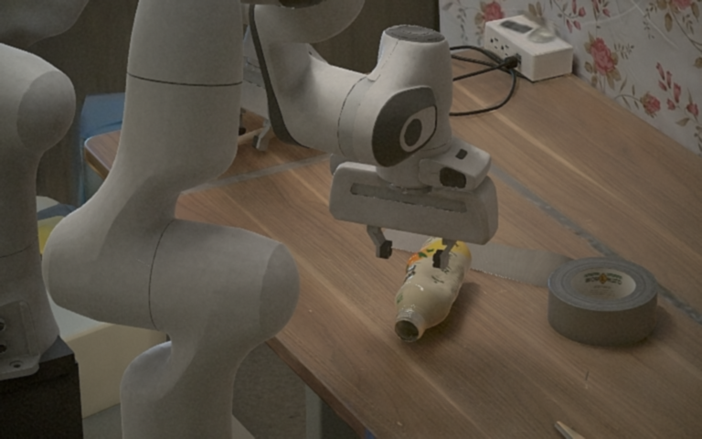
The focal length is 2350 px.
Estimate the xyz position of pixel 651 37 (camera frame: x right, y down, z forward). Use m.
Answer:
(0.422, -0.255, 3.305)

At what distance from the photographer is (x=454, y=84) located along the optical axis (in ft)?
11.425

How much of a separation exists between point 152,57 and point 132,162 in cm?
10.3

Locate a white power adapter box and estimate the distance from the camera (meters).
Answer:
(510,36), 3.519 meters

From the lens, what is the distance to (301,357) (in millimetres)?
2807

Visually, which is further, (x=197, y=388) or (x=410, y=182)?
(x=410, y=182)

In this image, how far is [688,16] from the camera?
3.216 meters

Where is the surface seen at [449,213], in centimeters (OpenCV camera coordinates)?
(11.4, -0.7, 272.0)

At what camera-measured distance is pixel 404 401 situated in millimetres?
2719

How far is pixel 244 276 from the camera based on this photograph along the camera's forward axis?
2205mm

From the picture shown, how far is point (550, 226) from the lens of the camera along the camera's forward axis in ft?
10.146

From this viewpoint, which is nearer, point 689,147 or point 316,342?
point 316,342

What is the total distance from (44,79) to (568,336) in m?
0.716

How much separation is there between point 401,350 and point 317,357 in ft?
0.334

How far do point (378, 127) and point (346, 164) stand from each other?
7.40 inches

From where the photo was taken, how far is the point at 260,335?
2.228 m

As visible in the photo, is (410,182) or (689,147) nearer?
(410,182)

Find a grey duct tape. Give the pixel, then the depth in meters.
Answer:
(611,294), 2.907 meters

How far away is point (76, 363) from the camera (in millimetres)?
2802
